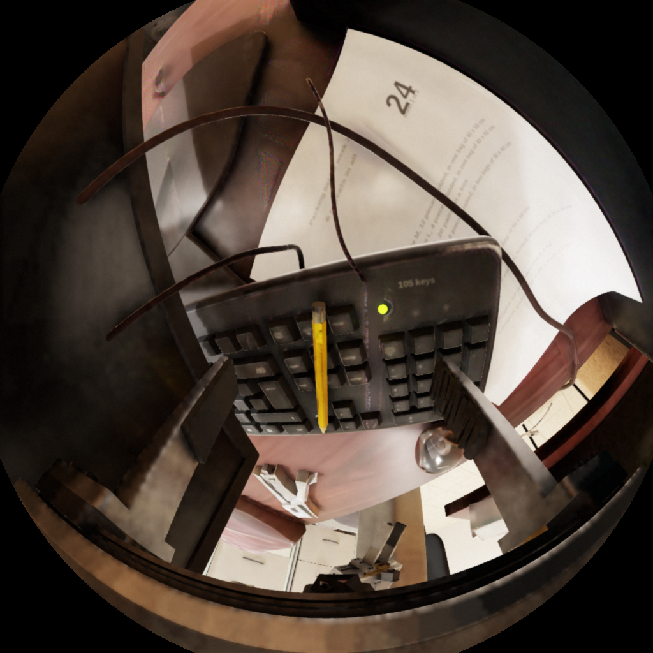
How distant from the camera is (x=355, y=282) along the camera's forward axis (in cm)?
13.1

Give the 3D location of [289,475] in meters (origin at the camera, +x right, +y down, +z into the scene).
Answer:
(-0.054, 0.216, 0.304)

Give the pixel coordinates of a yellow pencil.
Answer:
[323, 418]

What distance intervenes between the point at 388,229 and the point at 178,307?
0.142 m

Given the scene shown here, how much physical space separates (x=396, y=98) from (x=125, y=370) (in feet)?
0.727

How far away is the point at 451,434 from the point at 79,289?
11.61 inches

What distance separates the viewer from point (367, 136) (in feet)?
0.406

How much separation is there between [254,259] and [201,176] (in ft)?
0.258

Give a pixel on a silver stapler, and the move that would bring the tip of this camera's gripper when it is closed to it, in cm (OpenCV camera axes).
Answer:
[287, 489], offset (-6.0, 21.1, 18.2)

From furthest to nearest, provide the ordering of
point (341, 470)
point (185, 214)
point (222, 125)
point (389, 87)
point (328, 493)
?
point (328, 493)
point (341, 470)
point (185, 214)
point (222, 125)
point (389, 87)

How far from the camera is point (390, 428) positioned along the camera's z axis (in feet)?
0.763

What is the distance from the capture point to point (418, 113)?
0.350ft

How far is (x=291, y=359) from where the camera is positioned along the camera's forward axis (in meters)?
0.157

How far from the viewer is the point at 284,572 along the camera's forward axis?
0.937 metres

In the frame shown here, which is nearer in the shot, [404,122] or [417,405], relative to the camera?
[404,122]

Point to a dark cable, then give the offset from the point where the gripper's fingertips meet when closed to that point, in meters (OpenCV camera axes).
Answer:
(117,169), offset (-0.104, -0.099, -0.044)

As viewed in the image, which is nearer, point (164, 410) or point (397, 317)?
point (164, 410)

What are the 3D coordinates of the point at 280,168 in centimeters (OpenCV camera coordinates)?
(-3.2, -10.9, 14.1)

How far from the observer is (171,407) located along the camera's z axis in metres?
0.111

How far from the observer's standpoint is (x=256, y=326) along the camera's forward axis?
0.503 ft
